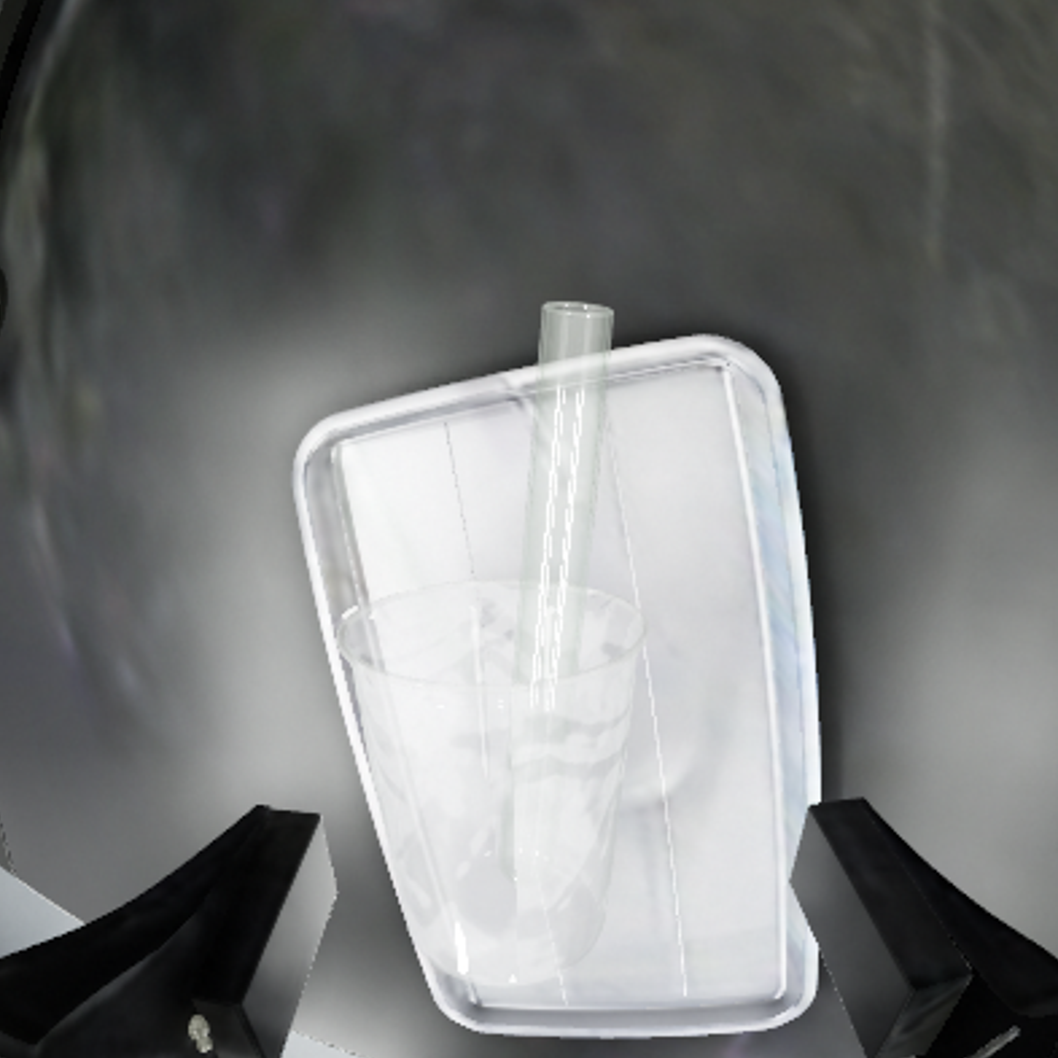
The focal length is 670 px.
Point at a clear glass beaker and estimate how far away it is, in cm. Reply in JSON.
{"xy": [485, 776], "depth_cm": 13.9}
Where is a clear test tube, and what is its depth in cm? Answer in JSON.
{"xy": [542, 604], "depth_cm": 17.7}
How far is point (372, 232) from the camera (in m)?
0.198
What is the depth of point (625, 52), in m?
0.170
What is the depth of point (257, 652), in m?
0.234
